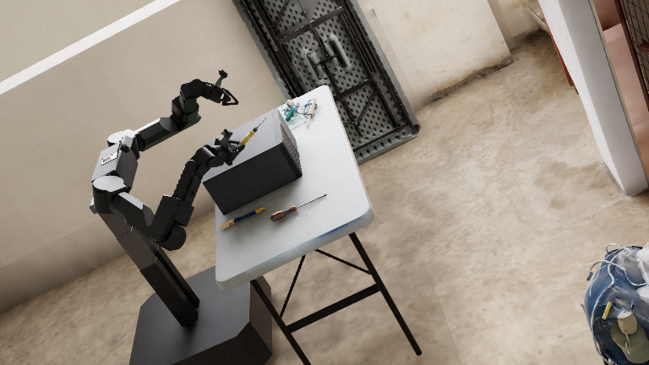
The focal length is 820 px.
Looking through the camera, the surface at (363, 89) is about 15 ft away.
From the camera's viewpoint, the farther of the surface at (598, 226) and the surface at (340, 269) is the surface at (340, 269).
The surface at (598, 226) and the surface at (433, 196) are 3 ft apart.
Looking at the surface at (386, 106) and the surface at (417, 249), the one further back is the surface at (386, 106).
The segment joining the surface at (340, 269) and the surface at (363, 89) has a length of 4 ft.
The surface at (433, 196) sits 13 ft from the camera.
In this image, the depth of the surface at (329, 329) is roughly 12 ft.
